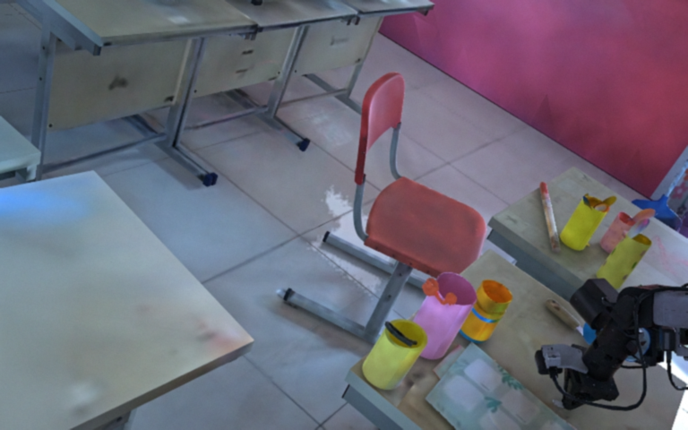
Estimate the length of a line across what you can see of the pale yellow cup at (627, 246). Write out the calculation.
Actual size ≈ 6.0 cm
Edge pixels: (620, 241), (642, 257)
Apparent size = √((642 − 620)² + (257 − 241)²) = 27 px
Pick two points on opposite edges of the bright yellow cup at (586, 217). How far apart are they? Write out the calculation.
Actual size ≈ 14.0 cm
Edge pixels: (570, 247), (598, 198)
Apparent size = √((598 − 570)² + (247 − 198)²) = 56 px
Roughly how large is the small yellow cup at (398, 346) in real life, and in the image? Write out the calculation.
Actual size ≈ 12.1 cm
Edge pixels: (377, 386), (412, 321)
Apparent size = √((412 − 377)² + (386 − 321)²) = 74 px
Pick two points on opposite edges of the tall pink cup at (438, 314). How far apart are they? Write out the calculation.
Actual size ≈ 7.6 cm
Edge pixels: (422, 304), (460, 327)
Apparent size = √((460 − 422)² + (327 − 304)²) = 44 px
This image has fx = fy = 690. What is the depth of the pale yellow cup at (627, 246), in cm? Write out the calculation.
Distance = focal length × actual size ÷ apparent size = 690 × 6.0 ÷ 27 = 153.3 cm
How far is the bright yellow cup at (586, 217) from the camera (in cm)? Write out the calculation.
Distance = focal length × actual size ÷ apparent size = 690 × 14.0 ÷ 56 = 172.5 cm
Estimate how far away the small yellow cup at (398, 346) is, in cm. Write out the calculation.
Distance = focal length × actual size ÷ apparent size = 690 × 12.1 ÷ 74 = 112.8 cm
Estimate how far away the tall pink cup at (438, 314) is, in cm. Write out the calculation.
Distance = focal length × actual size ÷ apparent size = 690 × 7.6 ÷ 44 = 119.2 cm
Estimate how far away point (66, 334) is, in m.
1.018
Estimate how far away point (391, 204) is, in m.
2.232
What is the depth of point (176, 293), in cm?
116.2
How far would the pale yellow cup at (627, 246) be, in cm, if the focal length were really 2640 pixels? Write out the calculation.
Distance = focal length × actual size ÷ apparent size = 2640 × 6.0 ÷ 27 = 586.7 cm
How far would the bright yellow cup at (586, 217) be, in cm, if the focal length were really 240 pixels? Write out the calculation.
Distance = focal length × actual size ÷ apparent size = 240 × 14.0 ÷ 56 = 60.0 cm
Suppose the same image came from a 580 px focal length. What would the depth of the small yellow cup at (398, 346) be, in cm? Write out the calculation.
Distance = focal length × actual size ÷ apparent size = 580 × 12.1 ÷ 74 = 94.8 cm
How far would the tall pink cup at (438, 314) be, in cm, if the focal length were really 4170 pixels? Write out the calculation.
Distance = focal length × actual size ÷ apparent size = 4170 × 7.6 ÷ 44 = 720.3 cm
